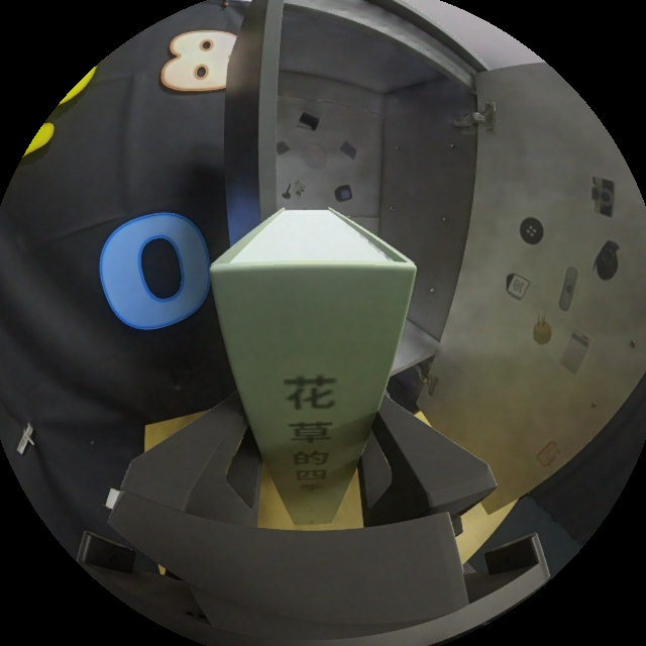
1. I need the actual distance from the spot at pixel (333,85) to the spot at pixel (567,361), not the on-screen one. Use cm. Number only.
68.2
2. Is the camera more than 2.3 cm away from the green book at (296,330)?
yes
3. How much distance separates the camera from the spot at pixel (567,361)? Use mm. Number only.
192
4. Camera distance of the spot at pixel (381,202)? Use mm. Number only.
557
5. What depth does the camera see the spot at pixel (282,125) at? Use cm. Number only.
36.6
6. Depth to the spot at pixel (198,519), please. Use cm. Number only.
2.8
